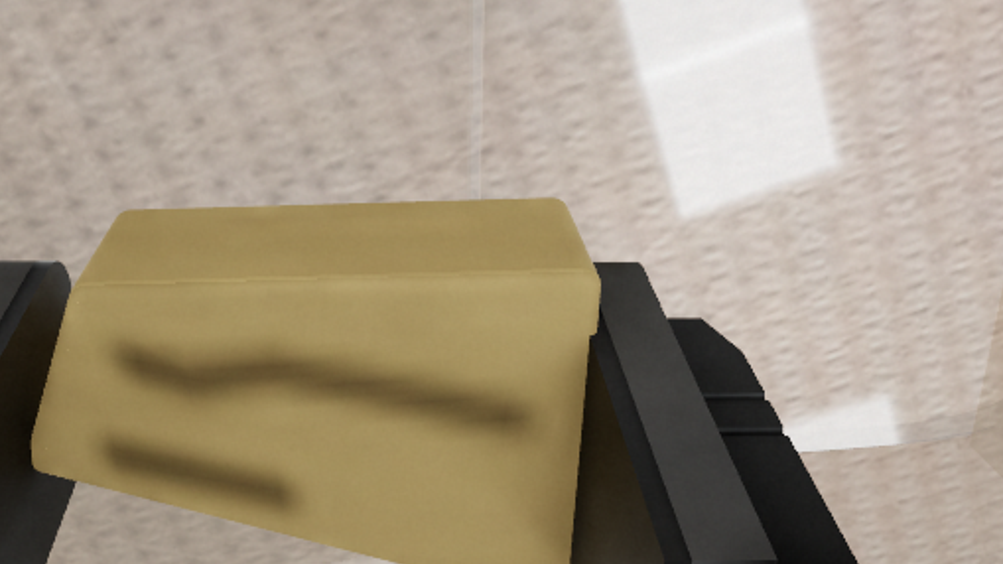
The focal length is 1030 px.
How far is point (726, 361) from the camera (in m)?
0.084
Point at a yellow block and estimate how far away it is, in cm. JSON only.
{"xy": [469, 424], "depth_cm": 8.3}
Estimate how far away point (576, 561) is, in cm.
8.6
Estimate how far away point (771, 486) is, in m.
0.071
